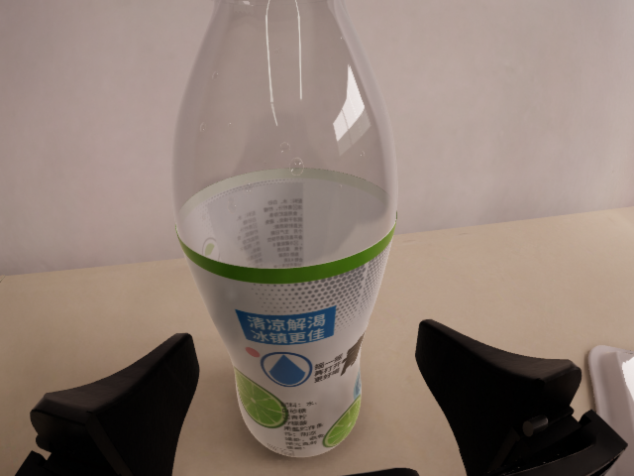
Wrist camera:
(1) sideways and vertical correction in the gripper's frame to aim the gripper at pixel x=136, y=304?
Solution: 0.152 m left, then 0.043 m down
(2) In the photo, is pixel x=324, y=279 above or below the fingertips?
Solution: above
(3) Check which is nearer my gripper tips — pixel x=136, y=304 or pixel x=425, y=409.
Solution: pixel x=425, y=409
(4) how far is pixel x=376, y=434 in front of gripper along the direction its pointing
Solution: 0.009 m
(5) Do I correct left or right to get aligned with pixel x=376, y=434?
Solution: right
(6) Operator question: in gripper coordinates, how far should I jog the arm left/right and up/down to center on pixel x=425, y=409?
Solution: 0.074 m right, then 0.069 m down
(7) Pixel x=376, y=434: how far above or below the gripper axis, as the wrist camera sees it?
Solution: 0.074 m down
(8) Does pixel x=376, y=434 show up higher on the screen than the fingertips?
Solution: no
